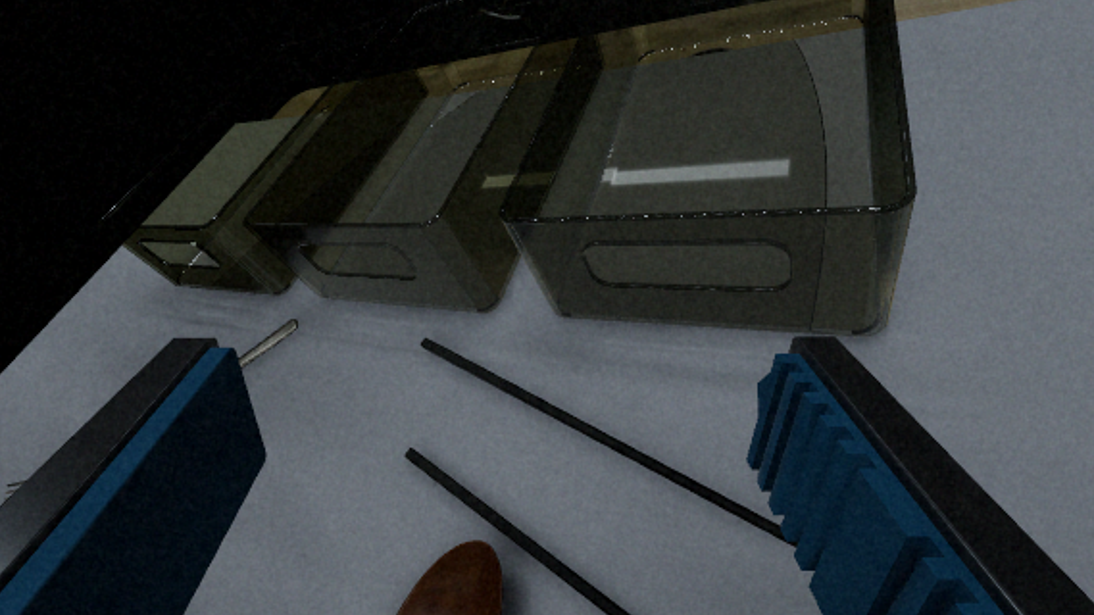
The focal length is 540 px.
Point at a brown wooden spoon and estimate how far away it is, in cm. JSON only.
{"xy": [470, 610], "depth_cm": 21.2}
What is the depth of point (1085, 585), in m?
0.156
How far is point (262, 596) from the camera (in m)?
0.254
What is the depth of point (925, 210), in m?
0.251
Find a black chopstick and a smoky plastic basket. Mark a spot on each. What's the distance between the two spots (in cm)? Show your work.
Black chopstick: at (568, 573), depth ~ 20.7 cm
Smoky plastic basket: at (422, 114), depth ~ 47.3 cm
Offset across the image ~ 27.7 cm
Depth offset = 47.3 - 20.7 = 26.6 cm
Total distance = sqrt(offset across the image**2 + depth offset**2) = sqrt(27.7**2 + 26.6**2) = 38.4 cm
